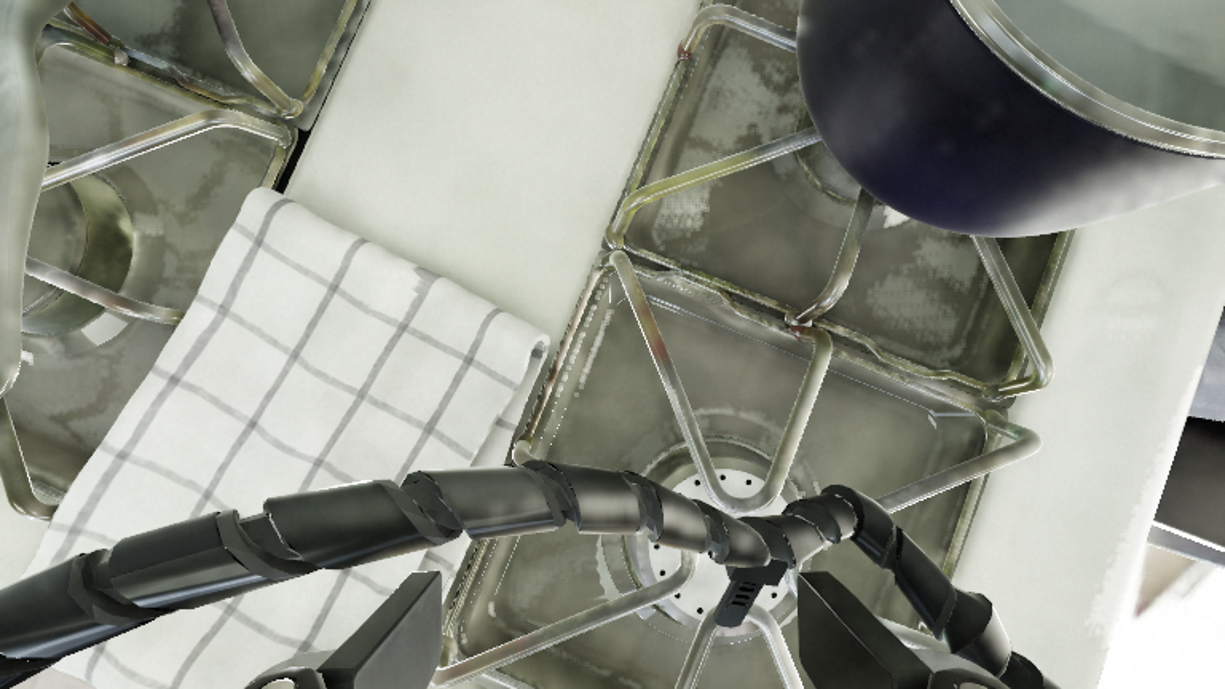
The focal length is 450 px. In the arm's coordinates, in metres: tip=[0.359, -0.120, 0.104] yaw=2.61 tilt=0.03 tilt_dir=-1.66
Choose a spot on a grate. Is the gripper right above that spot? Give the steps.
Grate: at (102, 157)
Spot straight below the gripper: (618, 508)
Error right in the picture ≈ -0.231 m
Error up in the picture ≈ 0.153 m
Picture right, in the arm's axes = (cos(yaw), sin(yaw)) = (cos(2.61), sin(2.61)) = (-0.862, 0.507)
Picture up, in the arm's axes = (-sin(yaw), cos(yaw)) = (-0.507, -0.862)
Move = error right × picture right + error up × picture up = -0.231 × (-0.862, 0.507) + 0.153 × (-0.507, -0.862) = (0.122, -0.249) m
New position = tip + move = (0.359, -0.120) + (0.122, -0.249) = (0.481, -0.369) m
Distance to move = √(0.122² + (-0.249)²) = 0.277 m
Lined up (within 0.02 m)? 0.277 ≥ 0.02, so no
